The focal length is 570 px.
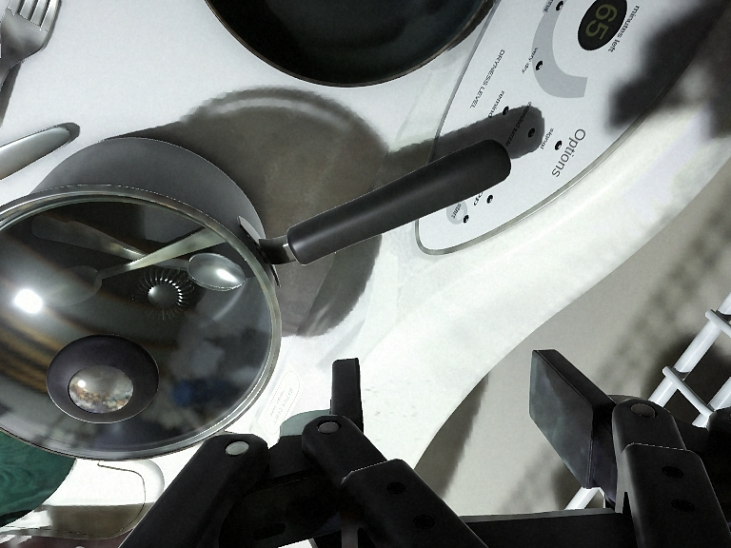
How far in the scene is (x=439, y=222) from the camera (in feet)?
1.320

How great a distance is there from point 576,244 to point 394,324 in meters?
0.142

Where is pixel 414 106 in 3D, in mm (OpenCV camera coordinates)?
(37, -126, 426)

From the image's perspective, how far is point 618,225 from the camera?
1.133 feet

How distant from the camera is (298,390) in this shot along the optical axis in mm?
499

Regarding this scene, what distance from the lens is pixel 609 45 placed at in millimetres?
327

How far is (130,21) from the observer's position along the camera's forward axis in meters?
0.366

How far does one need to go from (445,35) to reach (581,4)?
84 millimetres

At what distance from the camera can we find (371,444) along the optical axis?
0.362 ft

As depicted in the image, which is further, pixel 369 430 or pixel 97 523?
pixel 97 523

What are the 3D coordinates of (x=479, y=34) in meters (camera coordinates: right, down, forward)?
(0.078, -0.164, 0.388)

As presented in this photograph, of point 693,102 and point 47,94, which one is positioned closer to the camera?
point 693,102

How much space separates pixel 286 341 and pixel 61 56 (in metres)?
0.275

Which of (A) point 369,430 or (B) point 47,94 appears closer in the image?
(B) point 47,94

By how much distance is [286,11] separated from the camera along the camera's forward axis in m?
0.378

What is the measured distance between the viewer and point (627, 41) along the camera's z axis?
0.321 metres

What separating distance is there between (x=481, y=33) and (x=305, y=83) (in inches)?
4.97
